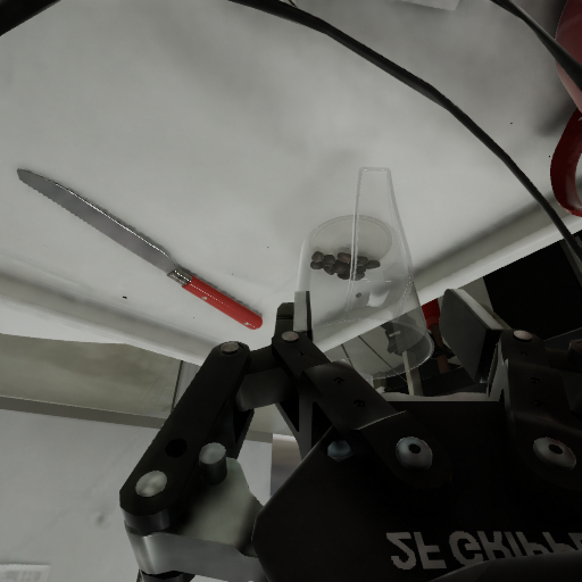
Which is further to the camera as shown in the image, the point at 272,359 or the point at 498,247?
the point at 498,247

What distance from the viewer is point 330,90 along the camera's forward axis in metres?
0.175

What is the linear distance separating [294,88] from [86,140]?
114 millimetres

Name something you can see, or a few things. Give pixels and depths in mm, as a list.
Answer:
- red handled knife (223, 302): 314 mm

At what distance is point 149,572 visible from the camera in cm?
7.4

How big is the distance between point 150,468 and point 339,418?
40 mm

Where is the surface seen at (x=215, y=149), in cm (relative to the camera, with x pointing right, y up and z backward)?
(-4.1, 7.6, -20.3)

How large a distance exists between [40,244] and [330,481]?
0.932 feet

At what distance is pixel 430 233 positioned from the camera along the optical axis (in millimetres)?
253

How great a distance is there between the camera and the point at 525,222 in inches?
8.99

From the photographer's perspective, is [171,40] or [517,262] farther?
[517,262]

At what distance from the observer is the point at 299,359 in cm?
11.0

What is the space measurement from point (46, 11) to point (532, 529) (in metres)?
0.225

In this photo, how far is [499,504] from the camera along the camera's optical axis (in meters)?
0.070

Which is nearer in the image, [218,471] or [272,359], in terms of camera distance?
[218,471]

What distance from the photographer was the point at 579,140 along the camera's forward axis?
0.174 meters

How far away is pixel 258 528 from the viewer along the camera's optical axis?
2.63 inches

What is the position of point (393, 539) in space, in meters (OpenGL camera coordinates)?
(0.017, -0.041, -0.063)
